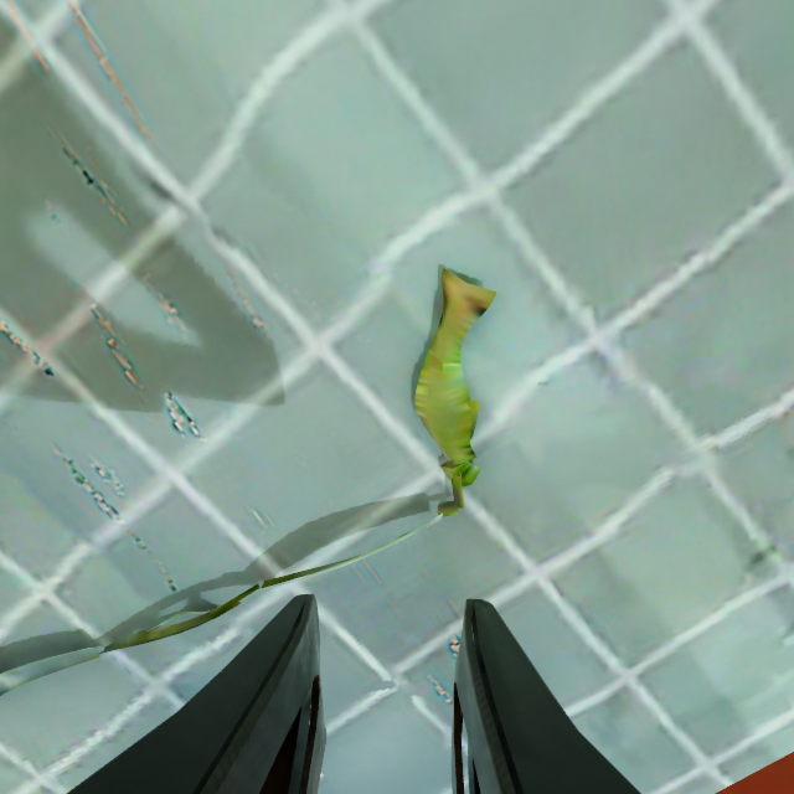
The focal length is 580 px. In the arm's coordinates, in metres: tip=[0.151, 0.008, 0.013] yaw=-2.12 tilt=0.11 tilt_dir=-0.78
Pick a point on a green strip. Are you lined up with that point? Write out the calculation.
Green strip: pixel (452, 436)
Where the gripper would land: (392, 498)
Offset right in the image ≈ 0.014 m
Offset up in the image ≈ 0.018 m
Image right, in the arm's axes = (cos(yaw), sin(yaw)) = (cos(-2.12), sin(-2.12)) = (-0.522, -0.853)
Image up, in the arm's axes = (-sin(yaw), cos(yaw)) = (0.853, -0.522)
Move = offset right × image right + offset up × image up = 0.014 × (-0.522, -0.853) + 0.018 × (0.853, -0.522) = (0.008, -0.021) m
New position = tip + move = (0.151, 0.008) + (0.008, -0.021) = (0.159, -0.013) m
Length of the move = √(0.008² + (-0.021)²) = 0.022 m
Lined up (within 0.02 m)? 0.022 ≥ 0.02, so no
